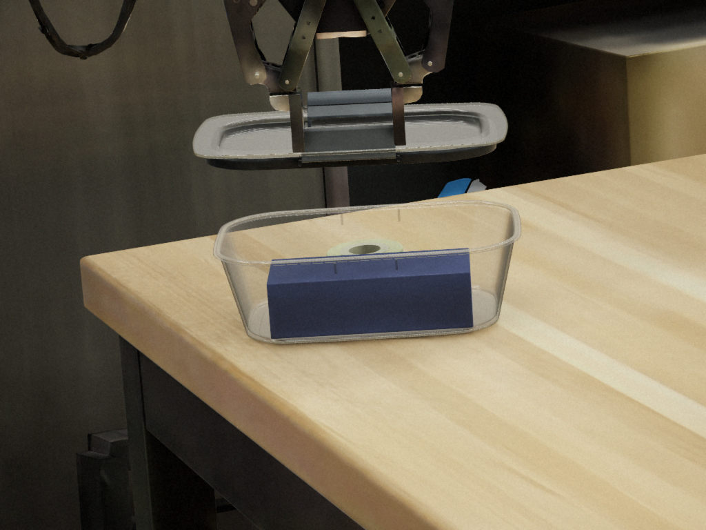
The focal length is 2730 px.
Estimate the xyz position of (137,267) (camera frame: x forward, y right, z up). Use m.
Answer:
(1.931, -0.152, -0.002)

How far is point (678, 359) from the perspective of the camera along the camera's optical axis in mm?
1636

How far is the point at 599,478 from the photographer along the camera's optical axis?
144.3cm

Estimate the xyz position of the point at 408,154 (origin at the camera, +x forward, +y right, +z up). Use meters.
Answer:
(1.665, 0.034, 0.068)

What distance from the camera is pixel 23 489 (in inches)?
87.97

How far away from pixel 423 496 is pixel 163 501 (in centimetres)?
56.1

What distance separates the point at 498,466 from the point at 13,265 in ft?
2.649

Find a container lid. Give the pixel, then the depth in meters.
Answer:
(340, 121), 1.775 meters

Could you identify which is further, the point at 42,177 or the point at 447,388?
the point at 42,177

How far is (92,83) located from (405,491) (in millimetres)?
830

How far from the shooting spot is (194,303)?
1830 millimetres

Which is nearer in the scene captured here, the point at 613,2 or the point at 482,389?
the point at 482,389

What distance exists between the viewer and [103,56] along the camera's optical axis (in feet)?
7.204

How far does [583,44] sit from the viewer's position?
2.486 meters

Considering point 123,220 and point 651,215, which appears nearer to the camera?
point 651,215

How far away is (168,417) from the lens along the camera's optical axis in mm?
1892

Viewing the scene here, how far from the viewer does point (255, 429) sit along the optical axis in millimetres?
1648

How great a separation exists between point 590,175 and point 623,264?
0.866 feet

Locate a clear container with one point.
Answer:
[259,292]
